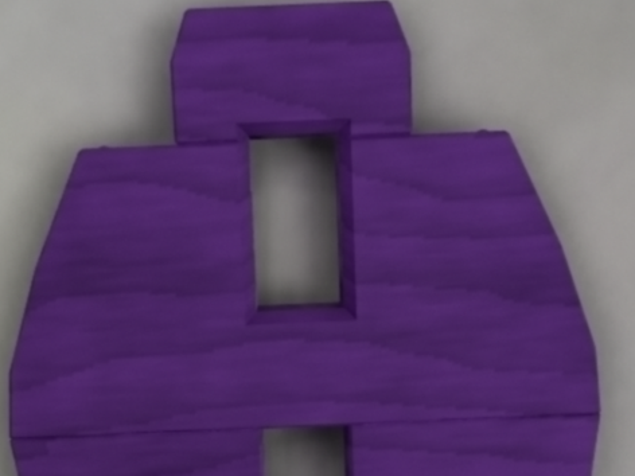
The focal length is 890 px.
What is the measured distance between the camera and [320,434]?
84 millimetres

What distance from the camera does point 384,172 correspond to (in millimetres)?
76

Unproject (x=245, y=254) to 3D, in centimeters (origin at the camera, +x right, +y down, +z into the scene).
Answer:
(-0.6, 0.2, 7.6)

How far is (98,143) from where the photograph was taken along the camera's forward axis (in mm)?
82

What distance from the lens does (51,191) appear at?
0.08 m

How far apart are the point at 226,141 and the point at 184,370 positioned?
2.0 cm

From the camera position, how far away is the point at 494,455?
0.254ft

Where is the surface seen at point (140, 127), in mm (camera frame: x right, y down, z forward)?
(-16, -10, 82)

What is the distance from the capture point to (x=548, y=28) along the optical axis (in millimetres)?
84

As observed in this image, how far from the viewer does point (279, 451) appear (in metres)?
0.08

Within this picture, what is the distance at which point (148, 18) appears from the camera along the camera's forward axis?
82mm

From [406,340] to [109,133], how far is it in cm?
3.3

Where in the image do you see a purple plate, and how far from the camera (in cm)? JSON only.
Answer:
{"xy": [178, 390], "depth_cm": 7.6}

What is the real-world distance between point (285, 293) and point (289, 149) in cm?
1.3

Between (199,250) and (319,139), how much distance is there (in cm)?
1.6
